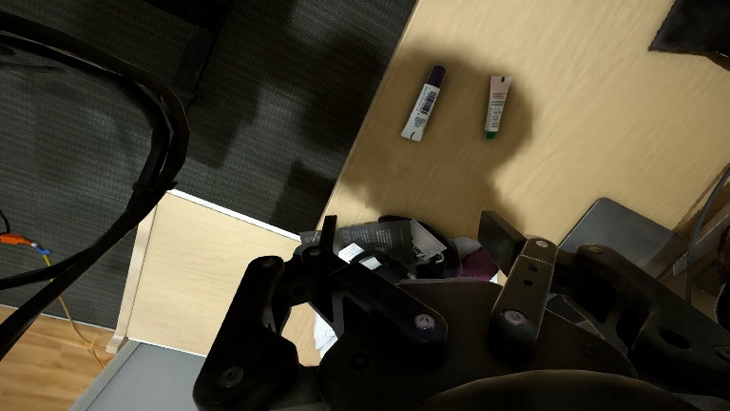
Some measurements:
<question>vertical offset, wrist-cam image, gripper line to the small white tube at pixel x=497, y=100</question>
<answer>6.7 cm up</answer>
<question>Robot self-check: advance 30 cm in gripper direction; still short of point x=247, y=236? Return a boolean.</question>
<answer>False</answer>
<question>Are my finger tips less than 10 cm off from point x=485, y=71? Return a boolean.</question>
<answer>False</answer>
<question>Point x=491, y=137: how far in front of the fingers, along the direction the hand points?</question>
<answer>17.1 cm</answer>
<question>If the end effector wanted to touch the white tube at pixel x=422, y=113, how should it shift along each of its own axes?</question>
<answer>4.4 cm right / 5.3 cm up / 16.5 cm forward</answer>
<question>How do I reposition the tool tip sideways and up or down so it's aimed at point x=247, y=236?</question>
<answer>22.0 cm left / 14.8 cm down</answer>
<question>In gripper terms, how much left/right and up/down until the tool tip points at point x=491, y=137?</question>
<answer>13.4 cm right / 2.5 cm up</answer>
